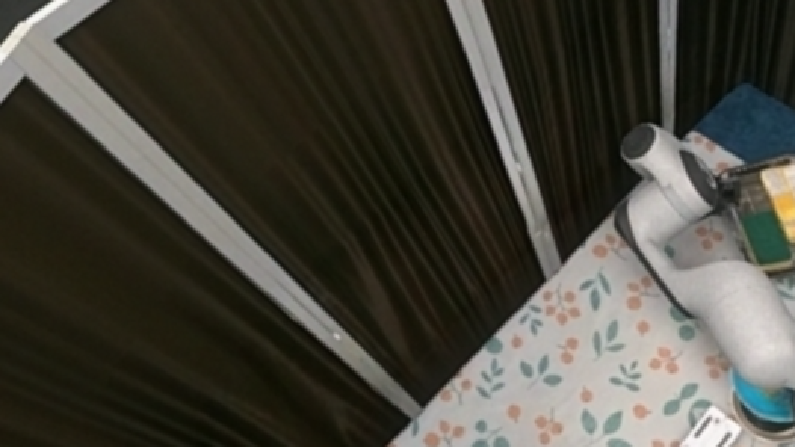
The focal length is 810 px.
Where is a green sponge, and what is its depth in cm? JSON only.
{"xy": [760, 228], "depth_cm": 155.5}
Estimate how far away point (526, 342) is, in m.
1.562
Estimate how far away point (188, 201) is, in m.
1.077
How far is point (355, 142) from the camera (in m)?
1.273
